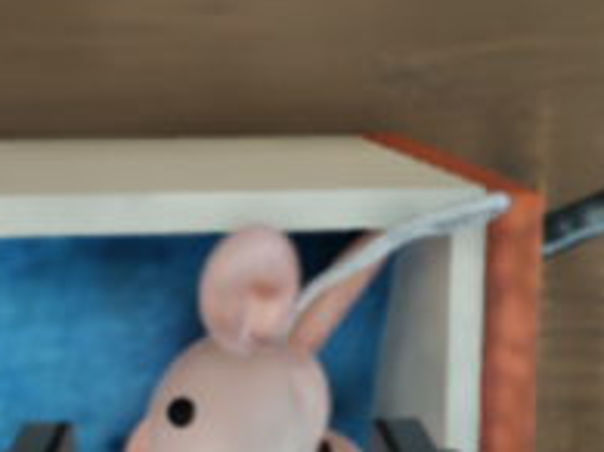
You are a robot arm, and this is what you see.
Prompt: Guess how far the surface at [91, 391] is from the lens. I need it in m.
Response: about 0.197 m

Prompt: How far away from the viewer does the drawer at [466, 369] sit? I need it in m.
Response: about 0.174 m

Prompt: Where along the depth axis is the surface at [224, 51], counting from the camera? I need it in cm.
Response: about 24.1 cm

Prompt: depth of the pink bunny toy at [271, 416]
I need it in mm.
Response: about 167 mm

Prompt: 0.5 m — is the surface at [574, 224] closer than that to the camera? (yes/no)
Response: yes

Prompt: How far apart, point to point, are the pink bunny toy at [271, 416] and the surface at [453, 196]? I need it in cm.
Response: about 4.6 cm

